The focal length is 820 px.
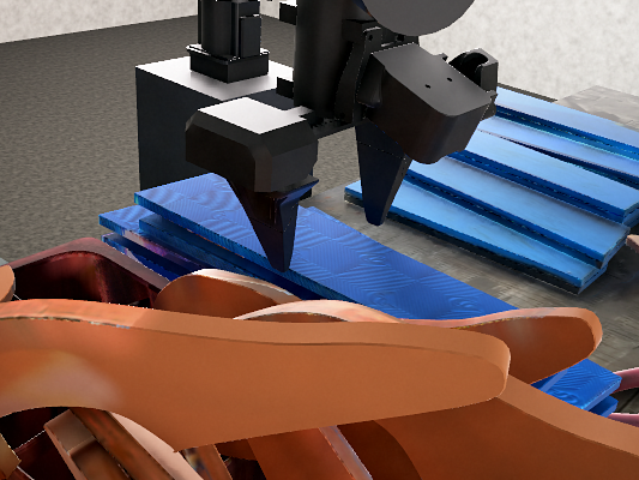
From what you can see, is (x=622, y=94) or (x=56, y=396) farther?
(x=622, y=94)

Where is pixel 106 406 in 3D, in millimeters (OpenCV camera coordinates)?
(-69, 54, 267)

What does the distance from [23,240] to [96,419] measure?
1.962 m

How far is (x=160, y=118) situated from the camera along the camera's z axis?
0.877 meters

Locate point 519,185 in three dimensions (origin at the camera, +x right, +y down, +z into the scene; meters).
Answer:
(0.225, -0.061, 0.911)

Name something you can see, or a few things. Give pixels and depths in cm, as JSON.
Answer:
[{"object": "plain blue strip", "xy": [523, 210], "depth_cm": 85.1}]

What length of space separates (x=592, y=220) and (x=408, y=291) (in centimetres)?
44.1

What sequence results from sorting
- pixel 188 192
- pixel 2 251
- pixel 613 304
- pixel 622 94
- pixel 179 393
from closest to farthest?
1. pixel 179 393
2. pixel 188 192
3. pixel 613 304
4. pixel 622 94
5. pixel 2 251

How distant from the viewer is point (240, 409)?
0.247m

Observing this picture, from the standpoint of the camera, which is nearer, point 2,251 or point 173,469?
point 173,469

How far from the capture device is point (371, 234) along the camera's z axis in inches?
33.37

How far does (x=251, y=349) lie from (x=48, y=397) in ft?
0.286

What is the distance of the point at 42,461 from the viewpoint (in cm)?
39.5

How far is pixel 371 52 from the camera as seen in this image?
1.365ft

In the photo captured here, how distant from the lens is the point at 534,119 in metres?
1.039

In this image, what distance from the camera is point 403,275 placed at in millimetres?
487

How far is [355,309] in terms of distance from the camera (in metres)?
0.307

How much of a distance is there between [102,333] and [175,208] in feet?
0.997
